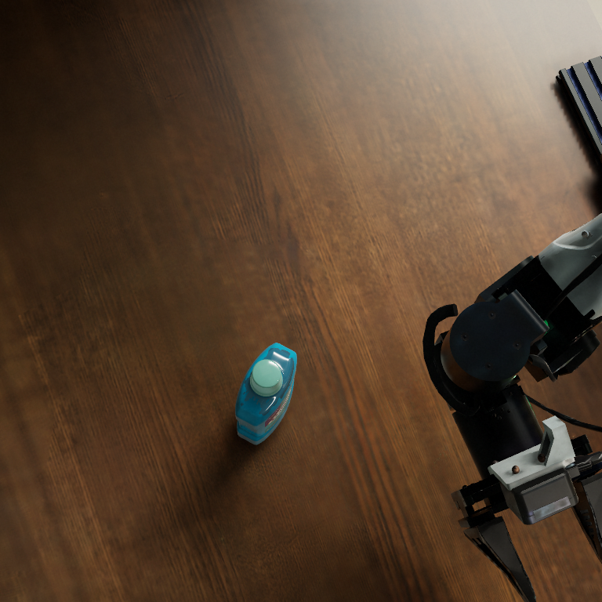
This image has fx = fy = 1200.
How much distance separates the camera from the blue mouthwash bottle @ (267,408)?
1020 millimetres, roughly.
Let me check the distance from the blue mouthwash bottle @ (267,408) to the surface at (379,259).
Somewhere around 247 millimetres.
Depth to the surface at (415,248), please.
About 1203 millimetres from the camera.
The surface at (379,259): more than 500 millimetres from the lens or not?
Yes.
